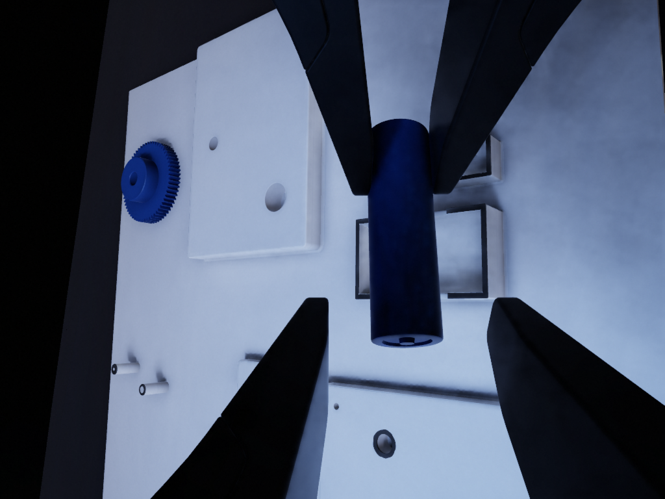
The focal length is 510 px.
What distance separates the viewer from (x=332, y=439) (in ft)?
0.856

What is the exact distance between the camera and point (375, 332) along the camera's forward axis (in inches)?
4.08

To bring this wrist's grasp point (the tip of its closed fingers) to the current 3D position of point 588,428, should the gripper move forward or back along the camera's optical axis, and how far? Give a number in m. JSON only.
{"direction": "back", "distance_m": 0.033}

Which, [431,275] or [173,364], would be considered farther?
[173,364]

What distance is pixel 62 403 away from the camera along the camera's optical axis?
0.471 meters

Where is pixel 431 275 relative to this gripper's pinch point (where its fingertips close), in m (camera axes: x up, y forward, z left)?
(0.008, 0.007, -0.006)

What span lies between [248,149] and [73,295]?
27.0 cm

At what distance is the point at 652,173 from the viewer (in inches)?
7.62

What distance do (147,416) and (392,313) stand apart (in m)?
0.331

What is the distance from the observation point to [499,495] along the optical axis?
8.16 inches

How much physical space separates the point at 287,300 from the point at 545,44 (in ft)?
0.763

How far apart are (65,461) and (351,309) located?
34.3 centimetres

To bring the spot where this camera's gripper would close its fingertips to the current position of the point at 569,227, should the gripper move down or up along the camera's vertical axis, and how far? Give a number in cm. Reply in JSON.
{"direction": "up", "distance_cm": 2.3}

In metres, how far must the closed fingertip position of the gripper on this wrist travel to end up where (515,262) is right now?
0.140

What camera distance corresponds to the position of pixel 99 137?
18.93 inches

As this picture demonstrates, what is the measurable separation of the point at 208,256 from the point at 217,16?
18.7 cm

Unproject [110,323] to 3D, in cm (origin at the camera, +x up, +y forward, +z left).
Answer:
(-6.2, 43.3, 18.7)

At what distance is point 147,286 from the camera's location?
0.394 metres

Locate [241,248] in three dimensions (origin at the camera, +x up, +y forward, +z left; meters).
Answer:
(0.001, 0.312, 0.055)

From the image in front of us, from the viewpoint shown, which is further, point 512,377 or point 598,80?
point 598,80

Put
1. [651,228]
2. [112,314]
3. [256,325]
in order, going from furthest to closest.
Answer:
[112,314] → [256,325] → [651,228]

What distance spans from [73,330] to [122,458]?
0.142m

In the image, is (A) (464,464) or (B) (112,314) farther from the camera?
(B) (112,314)

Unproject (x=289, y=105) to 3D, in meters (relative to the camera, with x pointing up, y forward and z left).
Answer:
(0.084, 0.299, 0.025)

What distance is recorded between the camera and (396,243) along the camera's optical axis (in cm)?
10.6

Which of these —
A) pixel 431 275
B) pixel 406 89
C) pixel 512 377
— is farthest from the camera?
pixel 406 89

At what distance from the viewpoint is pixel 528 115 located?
0.225 metres
